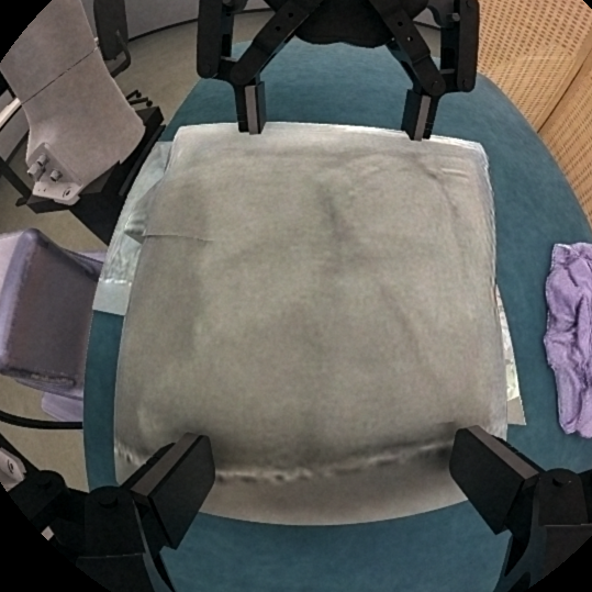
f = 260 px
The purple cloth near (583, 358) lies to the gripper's right.
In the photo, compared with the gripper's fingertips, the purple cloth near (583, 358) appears higher.
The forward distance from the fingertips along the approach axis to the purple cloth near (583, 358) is 7.9 centimetres.
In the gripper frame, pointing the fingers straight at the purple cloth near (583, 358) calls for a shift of 25.9 centimetres to the right and 1.6 centimetres down.
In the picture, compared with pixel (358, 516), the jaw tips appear higher.
